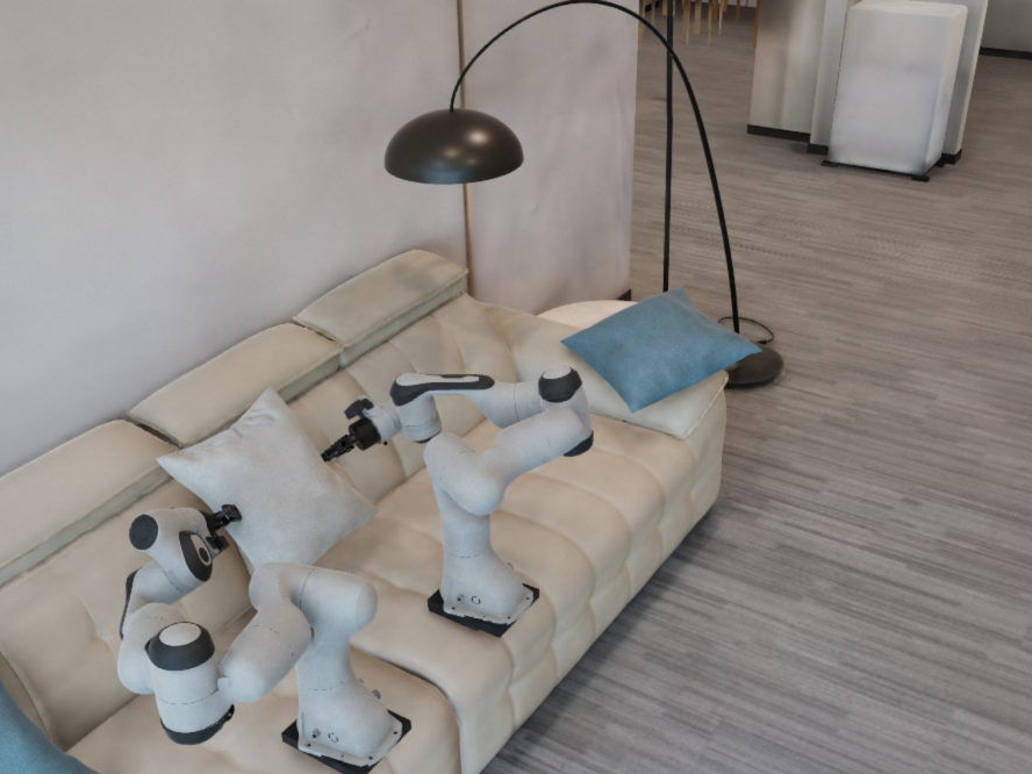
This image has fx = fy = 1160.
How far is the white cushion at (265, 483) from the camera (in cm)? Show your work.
Actual size ≈ 36.8 cm
Edges: (221, 432), (325, 551)
Apparent size = sqrt((325 - 221)^2 + (551 - 432)^2) = 158 px
Depth = focal length * actual size / apparent size = 1160 * 36.8 / 158 = 270.2 cm
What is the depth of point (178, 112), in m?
2.74
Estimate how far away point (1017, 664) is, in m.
3.10
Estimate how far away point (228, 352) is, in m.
3.03
